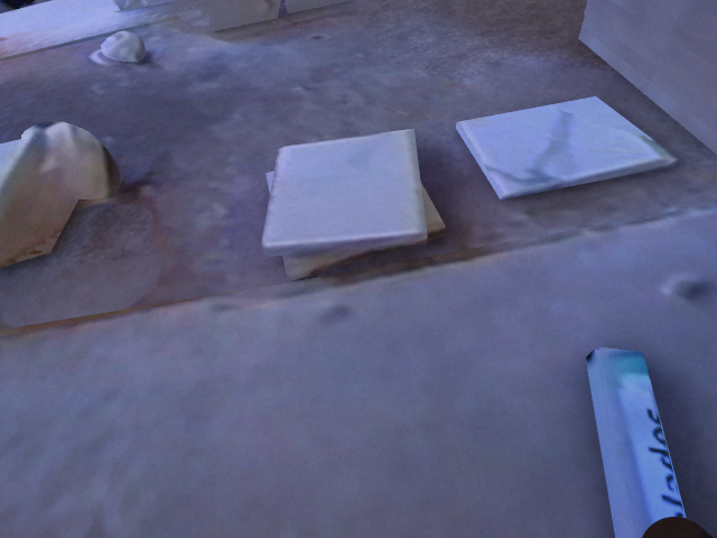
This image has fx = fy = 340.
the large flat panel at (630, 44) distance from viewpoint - 10.2 inches
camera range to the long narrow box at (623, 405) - 5.1 inches
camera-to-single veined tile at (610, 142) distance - 8.9 inches
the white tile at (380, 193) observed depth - 8.6 inches
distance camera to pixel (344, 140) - 10.1 inches
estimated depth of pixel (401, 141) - 9.6 inches
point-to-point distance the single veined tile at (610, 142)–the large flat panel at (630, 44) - 4.0 inches
